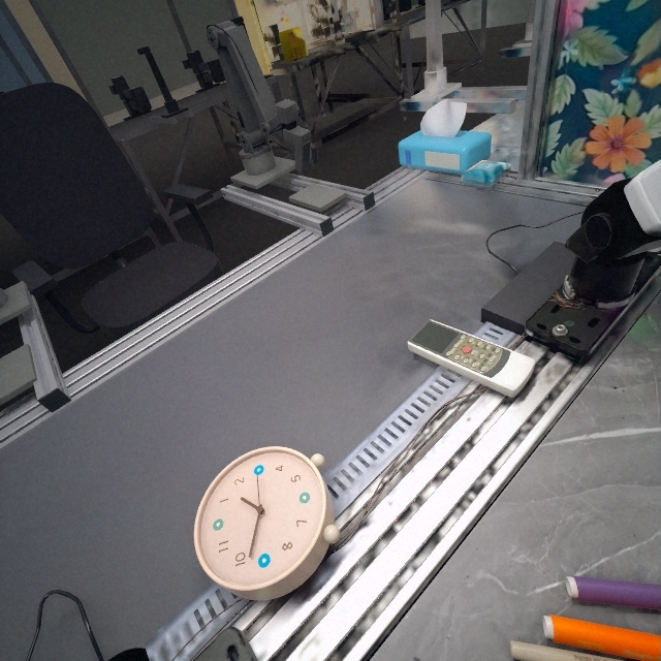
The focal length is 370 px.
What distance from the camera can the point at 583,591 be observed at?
26.8 cm

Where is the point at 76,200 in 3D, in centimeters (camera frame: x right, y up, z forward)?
(-93.0, 47.5, 137.1)

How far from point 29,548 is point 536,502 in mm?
527

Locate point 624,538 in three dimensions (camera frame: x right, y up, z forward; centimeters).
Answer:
(23.3, -16.5, 29.6)

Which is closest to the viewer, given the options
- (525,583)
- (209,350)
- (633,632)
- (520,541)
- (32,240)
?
(633,632)

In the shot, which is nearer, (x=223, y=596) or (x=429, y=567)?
(x=429, y=567)

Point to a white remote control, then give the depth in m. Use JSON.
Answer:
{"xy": [492, 365], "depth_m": 0.415}

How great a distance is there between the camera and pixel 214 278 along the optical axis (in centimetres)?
138.4

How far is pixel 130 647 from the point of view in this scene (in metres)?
0.322

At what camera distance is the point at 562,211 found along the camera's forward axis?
0.650m

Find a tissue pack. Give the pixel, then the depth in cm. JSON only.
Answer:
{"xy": [447, 153], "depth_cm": 80.1}

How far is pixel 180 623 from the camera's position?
322mm

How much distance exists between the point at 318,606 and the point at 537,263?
1.613 feet

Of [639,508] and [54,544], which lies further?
[54,544]

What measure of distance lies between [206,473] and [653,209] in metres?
0.506

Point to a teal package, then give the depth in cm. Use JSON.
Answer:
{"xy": [482, 177], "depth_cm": 74.3}

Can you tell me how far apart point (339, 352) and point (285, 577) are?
0.940ft

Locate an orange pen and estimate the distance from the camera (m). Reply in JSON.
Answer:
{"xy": [599, 639], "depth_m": 0.248}

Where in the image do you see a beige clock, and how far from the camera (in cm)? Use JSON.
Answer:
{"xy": [277, 505], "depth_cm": 33.8}

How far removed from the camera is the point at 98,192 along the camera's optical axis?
1.411m

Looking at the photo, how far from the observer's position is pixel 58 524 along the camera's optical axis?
426 millimetres

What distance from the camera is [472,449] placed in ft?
1.225

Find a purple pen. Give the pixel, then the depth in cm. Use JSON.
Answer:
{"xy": [621, 595], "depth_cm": 26.2}
